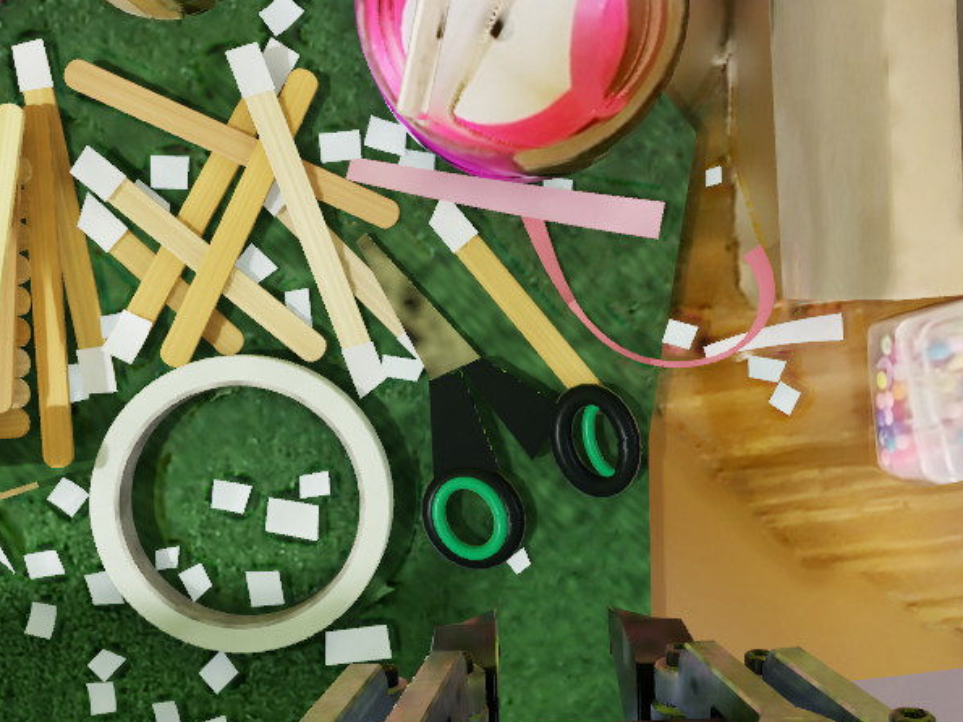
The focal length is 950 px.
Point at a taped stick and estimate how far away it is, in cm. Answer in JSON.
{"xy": [269, 133], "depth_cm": 30.3}
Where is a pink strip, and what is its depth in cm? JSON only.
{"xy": [521, 199], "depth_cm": 30.9}
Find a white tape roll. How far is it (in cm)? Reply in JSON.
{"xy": [104, 494], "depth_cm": 30.6}
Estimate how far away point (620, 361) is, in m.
0.316
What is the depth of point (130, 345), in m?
0.310
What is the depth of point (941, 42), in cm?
21.7
